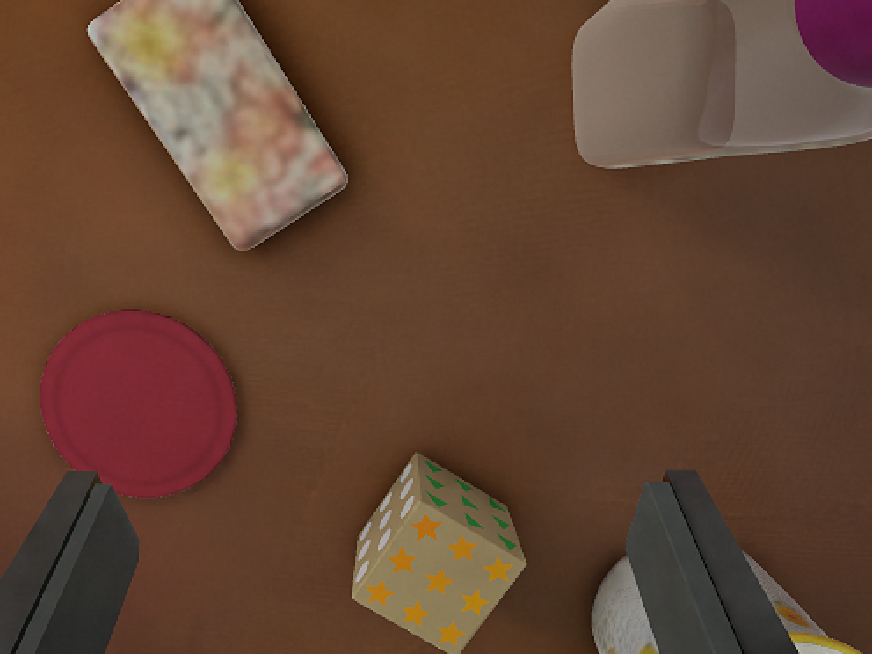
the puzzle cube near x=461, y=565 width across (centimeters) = 6.9
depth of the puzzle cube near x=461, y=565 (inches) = 10.8
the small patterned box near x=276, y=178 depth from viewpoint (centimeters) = 27.4
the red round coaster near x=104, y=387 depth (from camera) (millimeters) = 311
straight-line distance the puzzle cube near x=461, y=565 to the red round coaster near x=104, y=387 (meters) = 0.178
